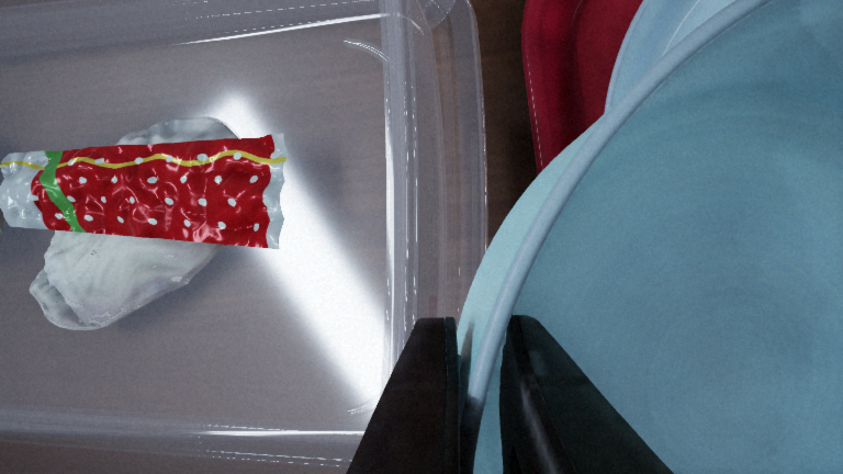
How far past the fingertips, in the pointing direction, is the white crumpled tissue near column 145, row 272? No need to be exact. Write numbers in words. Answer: Seven inches
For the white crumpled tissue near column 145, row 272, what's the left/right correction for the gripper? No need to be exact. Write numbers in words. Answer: Left: five inches
